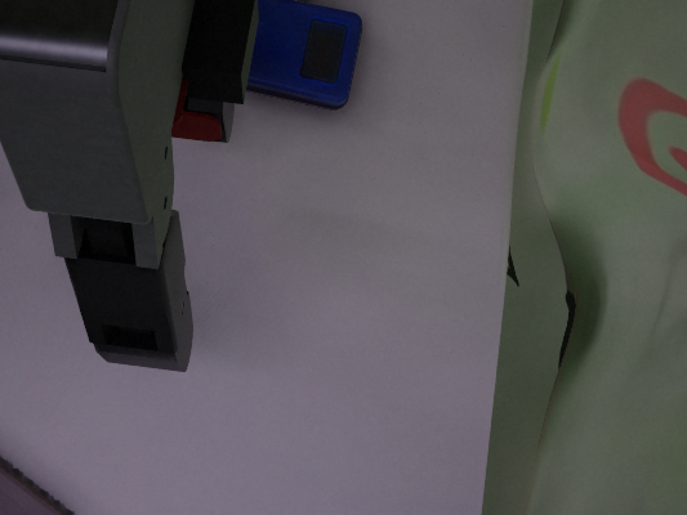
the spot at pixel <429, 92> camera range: 84 centimetres
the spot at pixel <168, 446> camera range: 81 centimetres
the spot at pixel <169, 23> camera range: 51 centimetres
